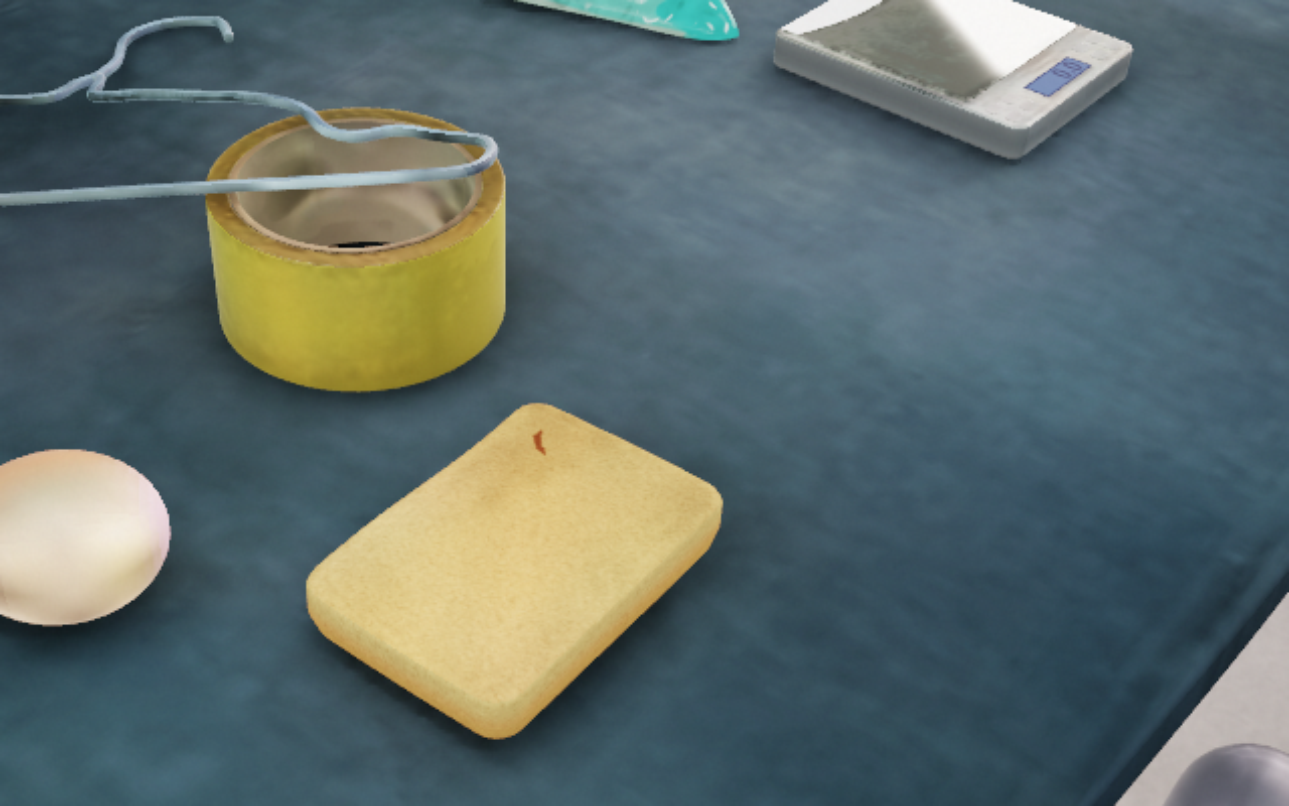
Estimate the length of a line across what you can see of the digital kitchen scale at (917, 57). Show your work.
Real size ≈ 13.0 cm
Edge pixels: (814, 9), (1087, 107)
Size in the image = √((1087 - 814)² + (107 - 9)²) = 290 px
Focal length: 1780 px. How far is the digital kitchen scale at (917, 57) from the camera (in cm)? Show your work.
Distance = focal length × real size / size in the image = 1780 × 13.0 / 290 = 79.8 cm
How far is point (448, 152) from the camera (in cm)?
63.7
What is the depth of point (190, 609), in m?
0.524
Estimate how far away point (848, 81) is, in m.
0.775
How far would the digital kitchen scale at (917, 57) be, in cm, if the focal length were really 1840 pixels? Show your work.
Distance = focal length × real size / size in the image = 1840 × 13.0 / 290 = 82.5 cm
